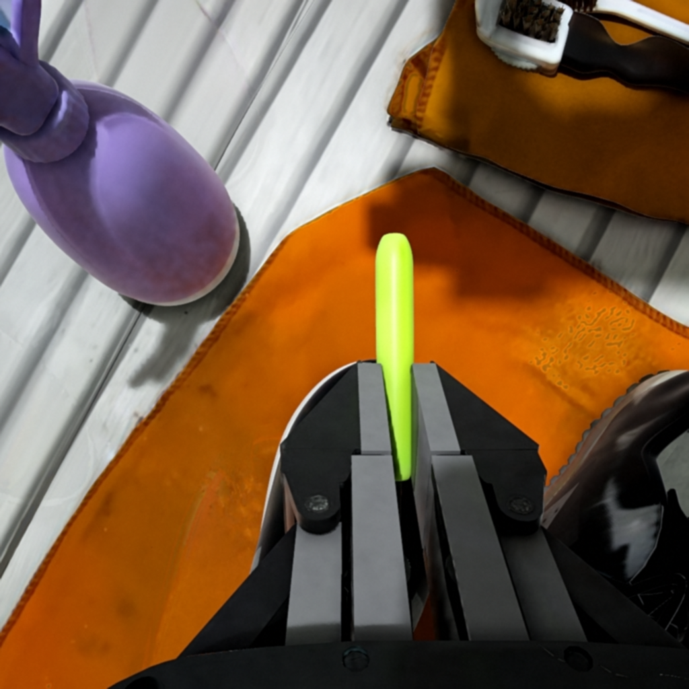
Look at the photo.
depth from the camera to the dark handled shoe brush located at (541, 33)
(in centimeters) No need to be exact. Close to 33 cm.
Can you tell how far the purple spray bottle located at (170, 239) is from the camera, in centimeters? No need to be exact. 25 cm or so.
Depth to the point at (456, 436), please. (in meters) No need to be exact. Somewhere near 0.12 m.
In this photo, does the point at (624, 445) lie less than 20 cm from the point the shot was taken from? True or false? false
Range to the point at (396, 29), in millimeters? Somewhere near 352 mm.
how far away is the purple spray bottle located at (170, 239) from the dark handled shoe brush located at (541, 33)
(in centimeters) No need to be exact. My estimate is 24 cm.
